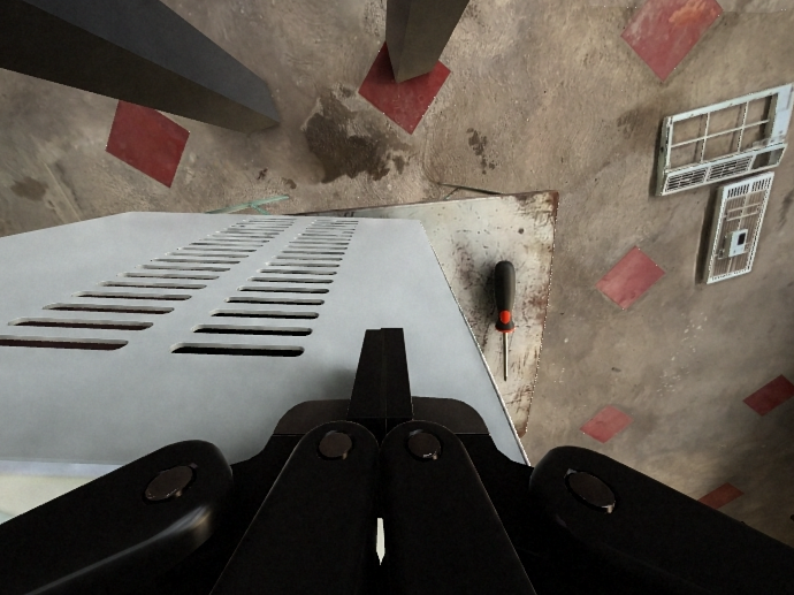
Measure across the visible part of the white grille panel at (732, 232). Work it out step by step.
Actual size ≈ 45.2 cm
Edge pixels: (721, 280), (745, 178)
Apparent size = sqrt((745 - 721)^2 + (280 - 178)^2) = 105 px
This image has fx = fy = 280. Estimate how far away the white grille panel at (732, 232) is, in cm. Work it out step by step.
Depth = focal length * actual size / apparent size = 280 * 45.2 / 105 = 120.5 cm
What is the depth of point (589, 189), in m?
1.140
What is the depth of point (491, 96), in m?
0.995
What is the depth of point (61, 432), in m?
0.072
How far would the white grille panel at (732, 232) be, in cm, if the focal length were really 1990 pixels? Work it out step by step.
Depth = focal length * actual size / apparent size = 1990 * 45.2 / 105 = 856.6 cm
